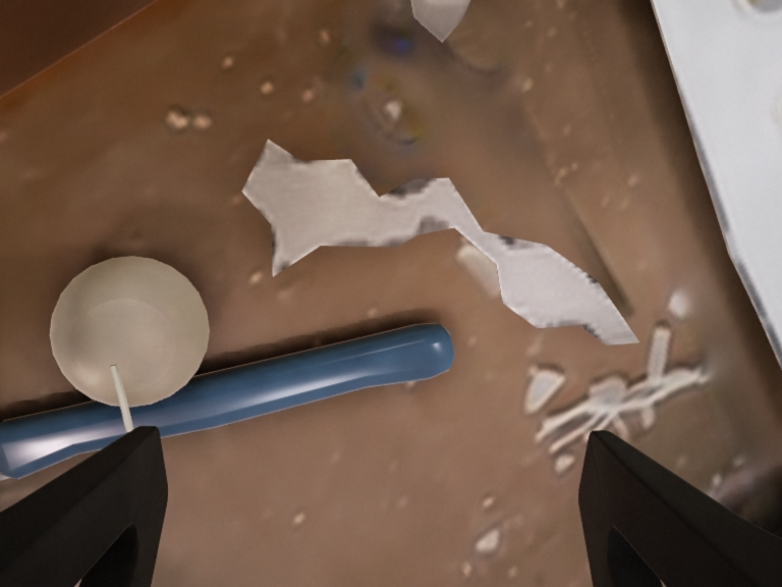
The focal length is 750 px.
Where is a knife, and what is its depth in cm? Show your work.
Position in the image: (415, 360)
Opposite edges: (285, 354), (297, 405)
Apparent size = sqrt((297 - 285)^2 + (405 - 354)^2) = 52 px
True size: about 1.3 cm
Depth = focal length * true size / apparent size = 750 * 1.3 / 52 = 18.8 cm
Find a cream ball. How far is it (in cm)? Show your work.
Position in the image: (152, 314)
Opposite edges: (74, 386), (184, 276)
Apparent size = sqrt((184 - 74)^2 + (386 - 276)^2) = 156 px
True size: about 3.3 cm
Depth = focal length * true size / apparent size = 750 * 3.3 / 156 = 15.9 cm
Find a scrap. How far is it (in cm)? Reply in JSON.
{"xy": [299, 224], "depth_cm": 19.2}
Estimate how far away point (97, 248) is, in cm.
18.4
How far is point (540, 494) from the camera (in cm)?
22.5
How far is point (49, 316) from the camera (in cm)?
18.5
